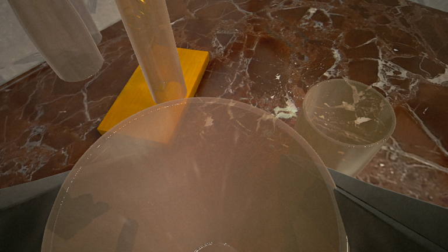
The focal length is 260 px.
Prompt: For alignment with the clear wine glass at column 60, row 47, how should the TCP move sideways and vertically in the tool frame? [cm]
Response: 15.7 cm to the left and 1.4 cm up, then it's aligned.

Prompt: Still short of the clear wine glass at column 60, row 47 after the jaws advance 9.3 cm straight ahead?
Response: yep

